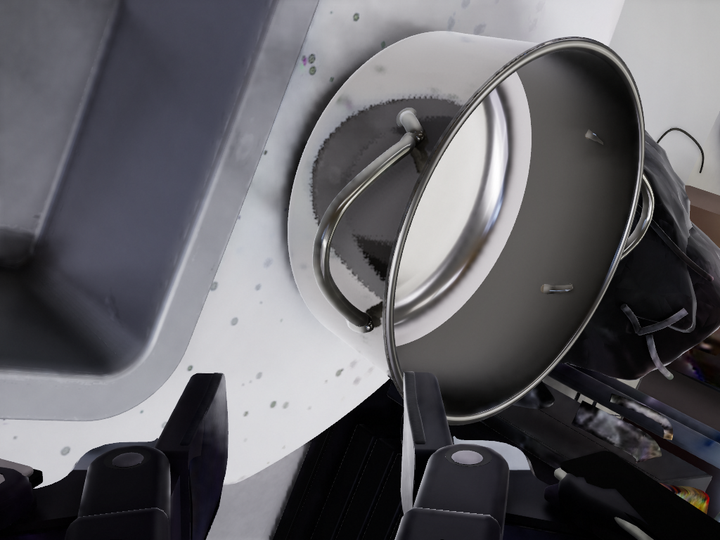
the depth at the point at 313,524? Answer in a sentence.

The distance between the lens and the point at 313,524 is 1.285 metres.

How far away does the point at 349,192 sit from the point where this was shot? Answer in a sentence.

Measured from the camera, the point at 349,192 is 0.212 metres away.

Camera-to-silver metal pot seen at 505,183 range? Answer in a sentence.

Seen from the camera, the silver metal pot seen at 505,183 lies at a depth of 0.345 metres.

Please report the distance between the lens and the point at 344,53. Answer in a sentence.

The point at 344,53 lies at roughly 0.269 metres from the camera.

